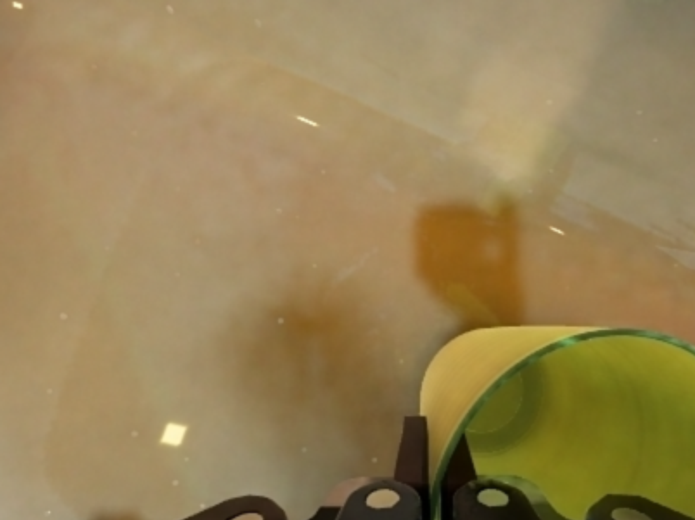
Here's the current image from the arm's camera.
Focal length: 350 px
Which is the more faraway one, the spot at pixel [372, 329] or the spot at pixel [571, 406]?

I'd go with the spot at pixel [372, 329].

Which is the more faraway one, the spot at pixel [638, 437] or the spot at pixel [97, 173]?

I'd go with the spot at pixel [97, 173].

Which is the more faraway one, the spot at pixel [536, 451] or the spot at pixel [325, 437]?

I'd go with the spot at pixel [325, 437].

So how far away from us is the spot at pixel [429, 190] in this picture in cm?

The camera is 15.0 cm from the spot at pixel [429, 190].

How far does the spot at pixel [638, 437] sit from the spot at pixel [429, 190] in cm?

My estimate is 11.8 cm.

